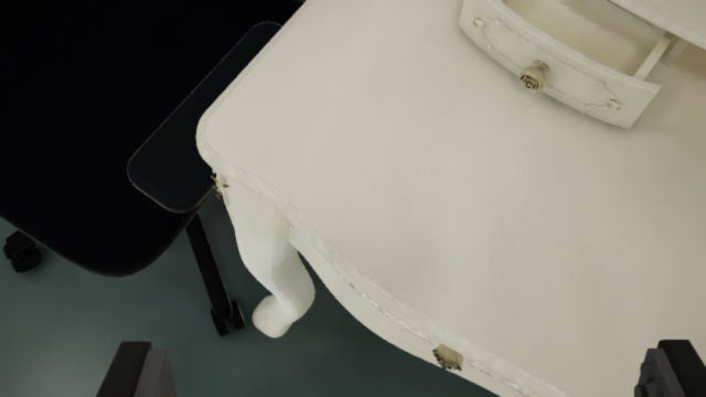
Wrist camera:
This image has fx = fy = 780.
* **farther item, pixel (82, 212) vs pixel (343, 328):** pixel (343, 328)
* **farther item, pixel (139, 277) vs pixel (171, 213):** pixel (139, 277)
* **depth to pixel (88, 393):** 1.34 meters
